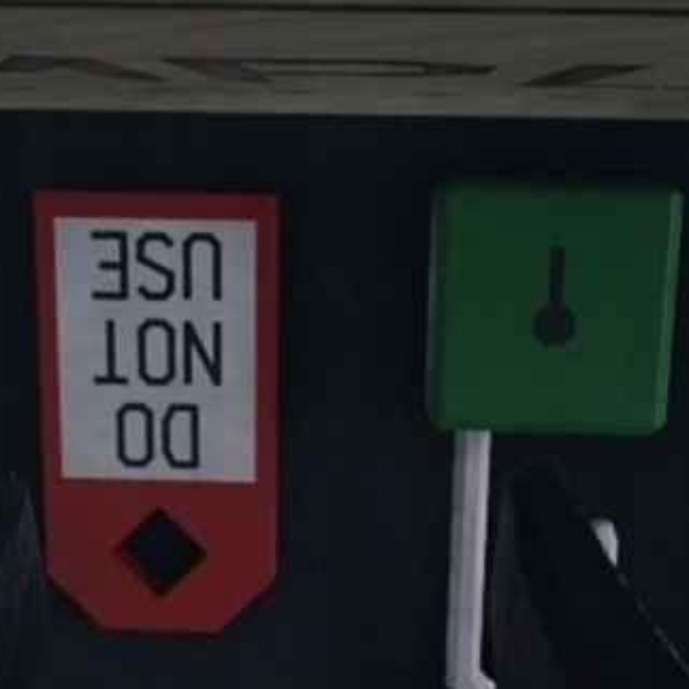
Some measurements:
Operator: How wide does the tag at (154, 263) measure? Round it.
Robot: roughly 4 centimeters
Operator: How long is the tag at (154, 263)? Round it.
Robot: Estimated 7 centimeters.
